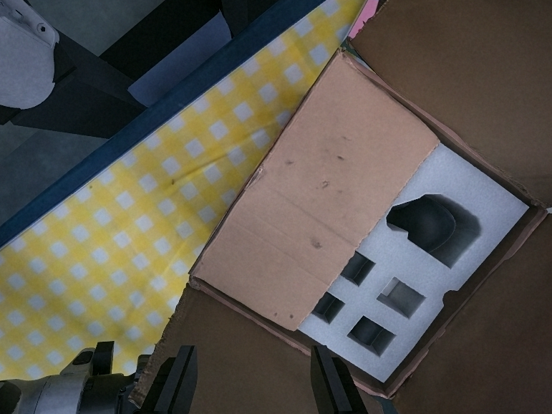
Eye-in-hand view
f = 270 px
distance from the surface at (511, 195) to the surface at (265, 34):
42.9 centimetres
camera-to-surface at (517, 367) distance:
29.0 centimetres
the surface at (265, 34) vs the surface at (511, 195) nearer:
the surface at (511, 195)
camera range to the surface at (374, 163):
32.6 centimetres
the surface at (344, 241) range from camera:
33.8 centimetres
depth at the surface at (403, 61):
27.1 centimetres
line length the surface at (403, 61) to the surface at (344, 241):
20.2 centimetres
